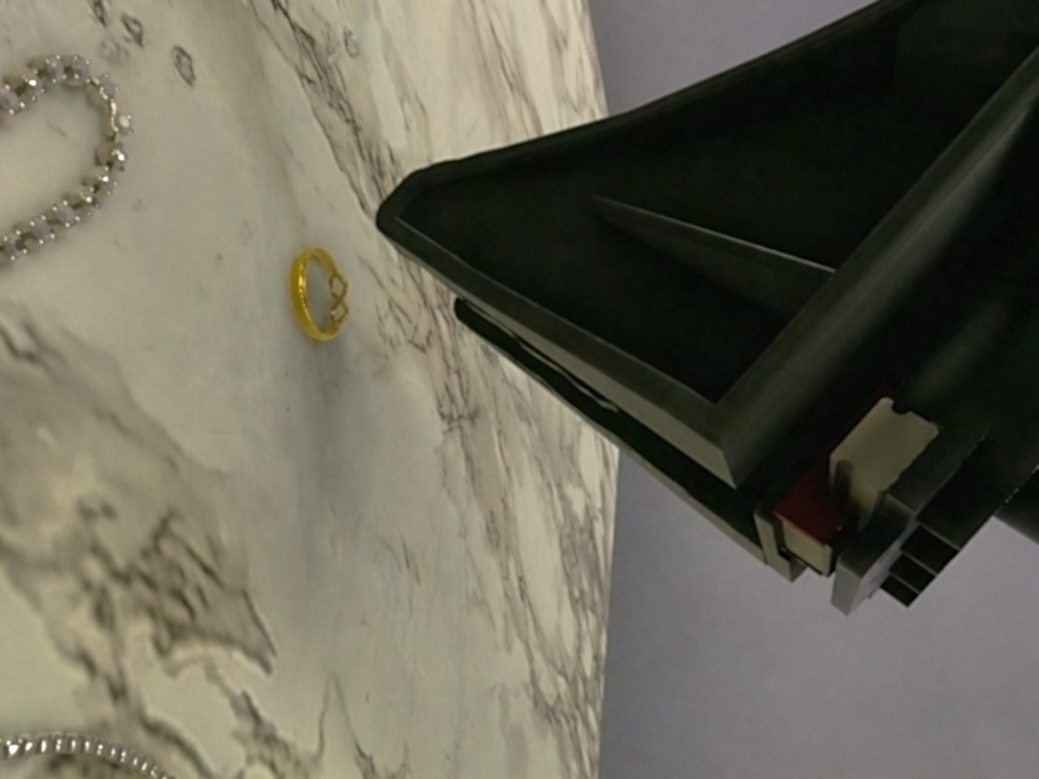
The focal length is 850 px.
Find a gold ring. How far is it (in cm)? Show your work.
Pixel: (296, 276)
Endpoints: (317, 246), (321, 340)
Size in pixels = √((321 − 317)² + (340 − 246)²) = 94 px
True size ≈ 1.9 cm
Distance from the camera = focal length × true size / size in pixels = 850 × 1.9 / 94 = 17.2 cm
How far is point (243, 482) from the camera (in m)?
0.15
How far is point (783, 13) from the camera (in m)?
0.53
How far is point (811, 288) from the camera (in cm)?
10.0
